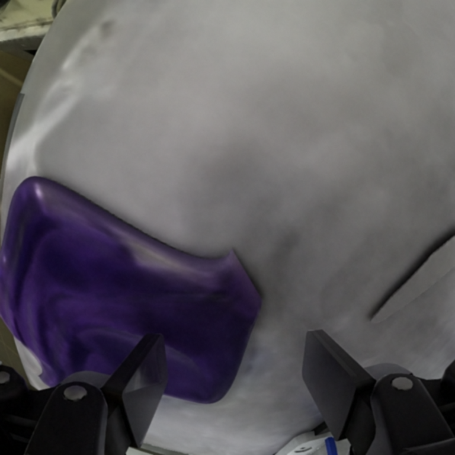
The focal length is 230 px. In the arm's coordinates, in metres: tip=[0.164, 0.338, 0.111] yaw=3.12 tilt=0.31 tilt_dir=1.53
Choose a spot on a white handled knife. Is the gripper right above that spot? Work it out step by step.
White handled knife: pixel (413, 290)
Going straight down, the gripper lands at: (234, 335)
Error right in the picture ≈ 0.090 m
Error up in the picture ≈ 0.014 m
Picture right, in the arm's axes = (cos(yaw), sin(yaw)) = (cos(3.12), sin(3.12)) = (-1.000, 0.022)
Picture up, in the arm's axes = (-sin(yaw), cos(yaw)) = (-0.022, -1.000)
Move = error right × picture right + error up × picture up = 0.090 × (-1.000, 0.022) + 0.014 × (-0.022, -1.000) = (-0.090, -0.012) m
New position = tip + move = (0.164, 0.338) + (-0.090, -0.012) = (0.074, 0.326) m
Distance to move = √((-0.090)² + (-0.012)²) = 0.091 m
Lined up (within 0.02 m)? 0.091 ≥ 0.02, so no
